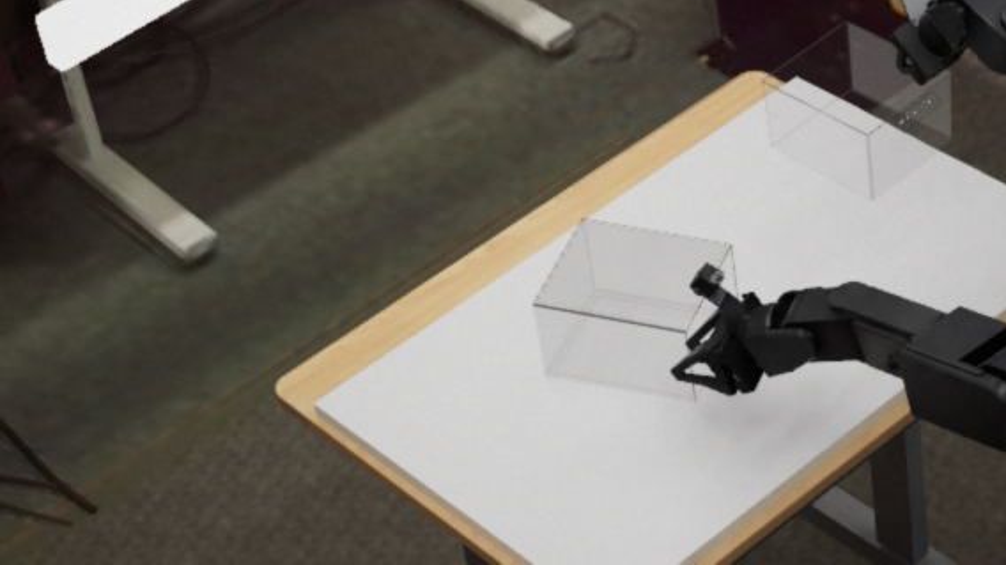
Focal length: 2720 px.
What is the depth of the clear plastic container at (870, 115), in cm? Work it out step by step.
True size ≈ 20.4 cm
Edge pixels: (781, 67), (938, 151)
Size in the image = √((938 − 781)² + (151 − 67)²) = 178 px
Distance = focal length × true size ÷ size in the image = 2720 × 20.4 ÷ 178 = 311.7 cm
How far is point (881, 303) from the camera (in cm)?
282.7
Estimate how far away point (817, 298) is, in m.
2.90
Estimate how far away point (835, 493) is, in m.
3.88
